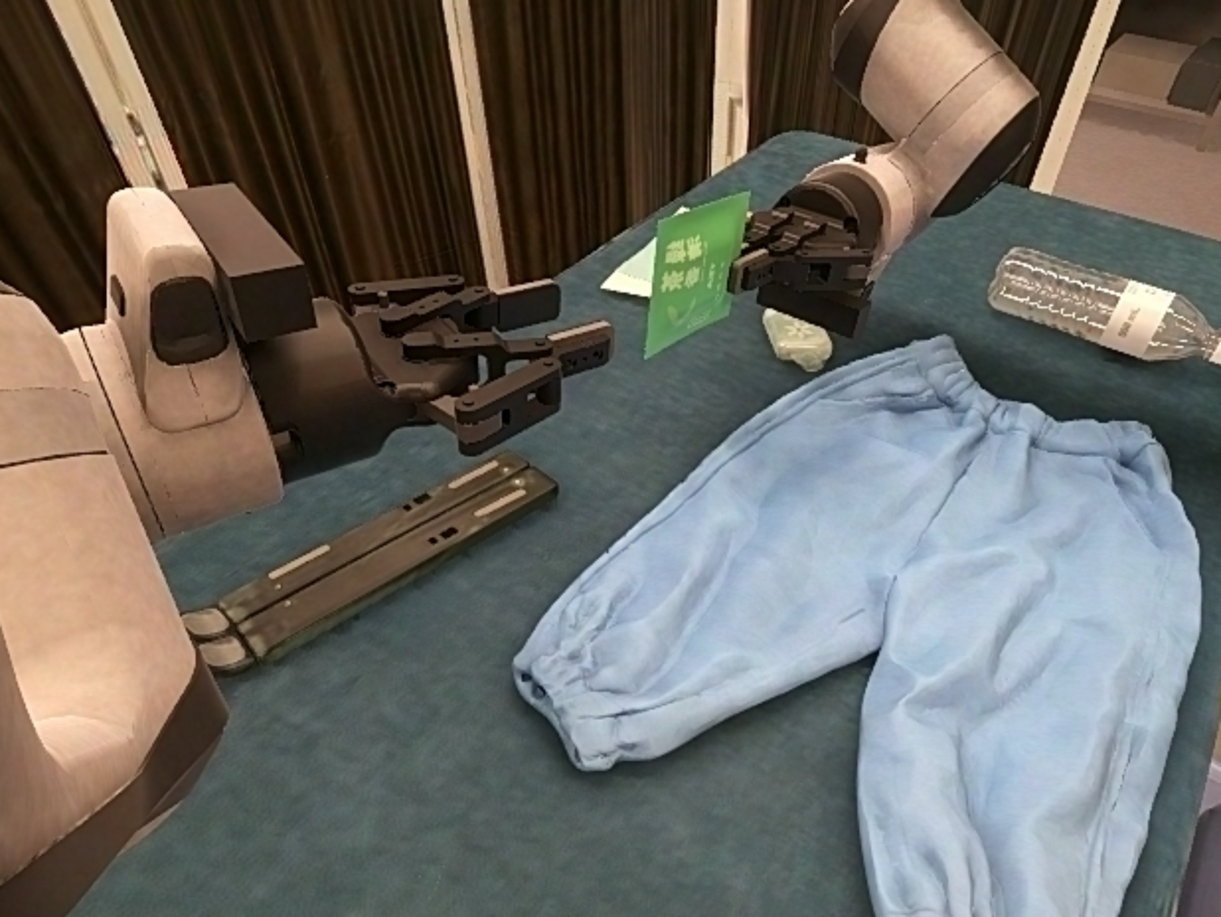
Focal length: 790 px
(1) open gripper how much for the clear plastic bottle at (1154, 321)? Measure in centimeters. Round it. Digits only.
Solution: 6
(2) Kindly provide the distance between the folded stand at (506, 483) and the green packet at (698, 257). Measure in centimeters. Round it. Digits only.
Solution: 26
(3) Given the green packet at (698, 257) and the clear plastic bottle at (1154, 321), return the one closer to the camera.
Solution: green packet
